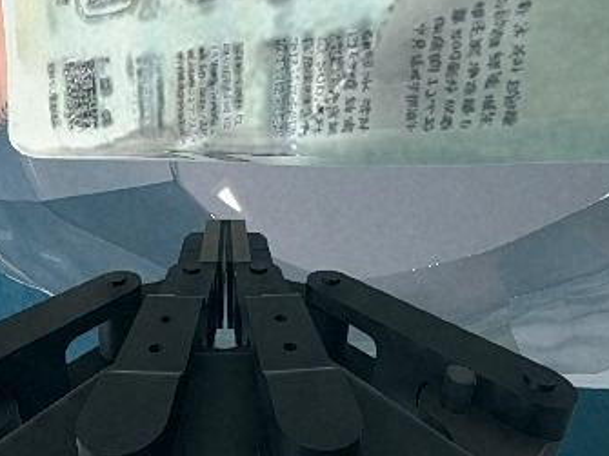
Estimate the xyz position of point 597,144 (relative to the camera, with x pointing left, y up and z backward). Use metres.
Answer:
(-0.071, 0.021, -0.118)

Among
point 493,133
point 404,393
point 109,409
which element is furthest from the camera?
point 493,133

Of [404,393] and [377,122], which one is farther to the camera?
[377,122]

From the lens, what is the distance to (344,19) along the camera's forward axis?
0.440 ft

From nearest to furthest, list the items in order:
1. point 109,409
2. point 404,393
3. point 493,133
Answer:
point 109,409
point 404,393
point 493,133

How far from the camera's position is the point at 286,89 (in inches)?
5.67

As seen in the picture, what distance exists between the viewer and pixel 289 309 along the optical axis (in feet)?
0.29

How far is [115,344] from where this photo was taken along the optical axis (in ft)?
0.34

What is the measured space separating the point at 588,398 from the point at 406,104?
0.24 m

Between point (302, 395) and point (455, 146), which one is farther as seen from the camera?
point (455, 146)

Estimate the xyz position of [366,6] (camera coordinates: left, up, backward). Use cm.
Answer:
(-1.7, 6.5, -13.1)

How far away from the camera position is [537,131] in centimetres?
12.1

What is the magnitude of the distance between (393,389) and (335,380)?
3.7 centimetres

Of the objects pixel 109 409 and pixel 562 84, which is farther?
pixel 562 84

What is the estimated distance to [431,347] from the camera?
0.298 ft

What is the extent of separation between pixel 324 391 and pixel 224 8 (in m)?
0.13

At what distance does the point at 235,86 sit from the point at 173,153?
40mm

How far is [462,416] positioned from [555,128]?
0.08 meters

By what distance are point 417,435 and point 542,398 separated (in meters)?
0.03

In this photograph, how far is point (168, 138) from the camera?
6.53 inches

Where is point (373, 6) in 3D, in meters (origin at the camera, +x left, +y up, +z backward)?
(-0.019, 0.065, -0.131)

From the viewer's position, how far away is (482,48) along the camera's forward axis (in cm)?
12.2

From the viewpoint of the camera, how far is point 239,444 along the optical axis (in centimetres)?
6.5
